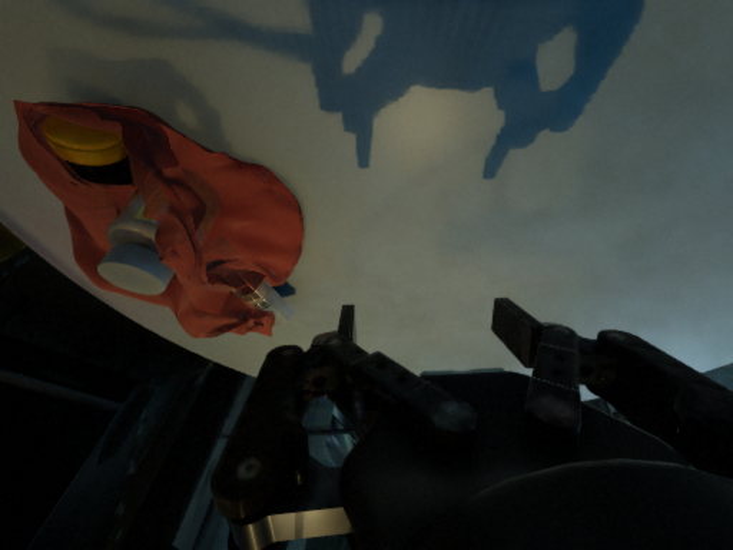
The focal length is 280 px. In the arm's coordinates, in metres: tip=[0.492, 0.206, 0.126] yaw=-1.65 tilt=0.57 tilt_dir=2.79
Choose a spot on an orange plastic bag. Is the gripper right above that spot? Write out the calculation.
Orange plastic bag: at (235, 229)
Spot straight below the gripper: (420, 210)
Gap right in the image ≈ -0.149 m
Gap up in the image ≈ 0.000 m
Image right, in the arm's axes = (cos(yaw), sin(yaw)) = (cos(-1.65), sin(-1.65)) = (-0.079, -0.997)
Image up, in the arm's axes = (-sin(yaw), cos(yaw)) = (0.997, -0.079)
Move = gap right × image right + gap up × image up = -0.149 × (-0.079, -0.997) + 0.000 × (0.997, -0.079) = (0.012, 0.149) m
Target = tip + move = (0.492, 0.206) + (0.012, 0.149) = (0.504, 0.355) m
Distance to move = √(0.012² + 0.149²) = 0.149 m
Lined up (within 0.02 m)? 0.149 ≥ 0.02, so no
